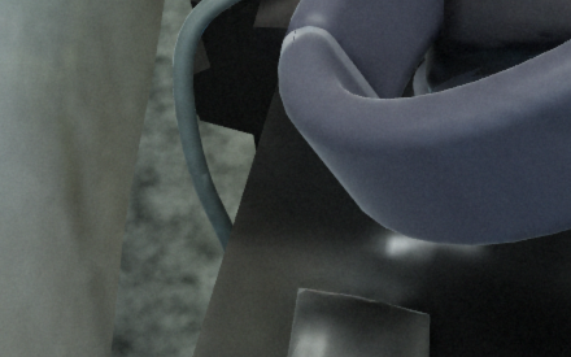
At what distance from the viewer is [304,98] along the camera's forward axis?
203mm

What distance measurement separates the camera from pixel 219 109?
1.566ft

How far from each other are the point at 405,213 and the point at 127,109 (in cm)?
40.5

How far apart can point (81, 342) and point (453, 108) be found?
1.328 ft

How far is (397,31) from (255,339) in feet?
0.425

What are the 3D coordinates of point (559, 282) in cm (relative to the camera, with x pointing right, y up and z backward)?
(6.4, -2.4, -34.7)

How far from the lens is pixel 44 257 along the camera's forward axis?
19.85 inches

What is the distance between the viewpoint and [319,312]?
1.113ft

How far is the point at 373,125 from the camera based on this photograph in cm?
18.7

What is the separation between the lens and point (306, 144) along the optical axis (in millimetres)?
378

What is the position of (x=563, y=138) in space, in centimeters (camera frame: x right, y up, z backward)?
(3.3, 0.5, -17.5)

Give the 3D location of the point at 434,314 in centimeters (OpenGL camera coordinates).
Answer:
(3.5, -3.2, -34.5)

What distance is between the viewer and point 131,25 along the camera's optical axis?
0.574 m

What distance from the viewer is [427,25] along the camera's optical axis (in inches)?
9.40

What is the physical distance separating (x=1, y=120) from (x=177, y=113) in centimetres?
6.9

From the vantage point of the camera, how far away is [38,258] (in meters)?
0.498
